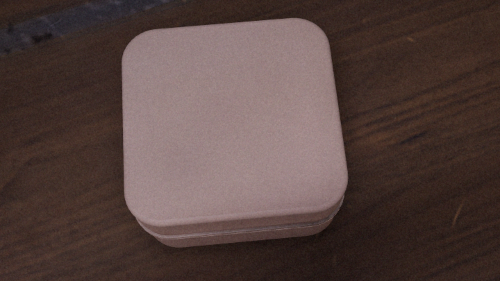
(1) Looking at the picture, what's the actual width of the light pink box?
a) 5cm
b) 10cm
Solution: b)
